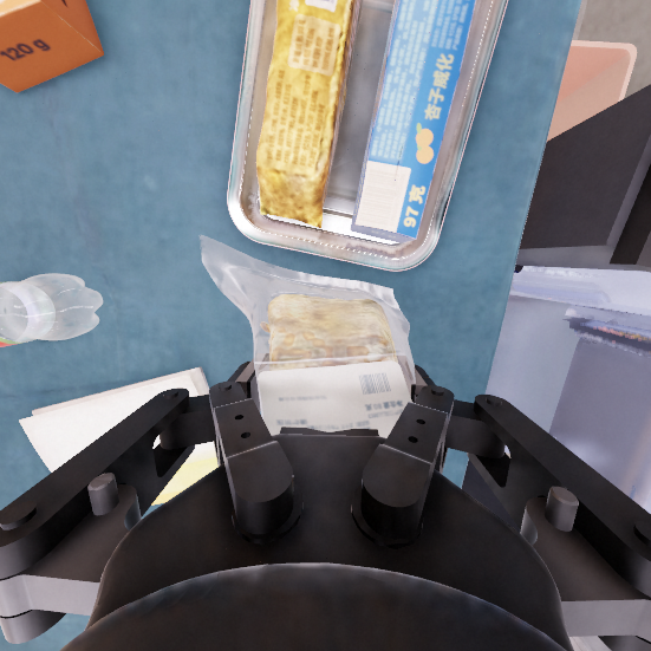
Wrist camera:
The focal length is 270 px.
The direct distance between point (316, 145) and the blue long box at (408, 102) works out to 66 millimeters.
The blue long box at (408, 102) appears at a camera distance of 168 millimeters.
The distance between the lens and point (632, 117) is 231 millimeters.
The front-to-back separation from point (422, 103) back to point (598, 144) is 92 millimeters.
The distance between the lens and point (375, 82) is 209 millimeters.
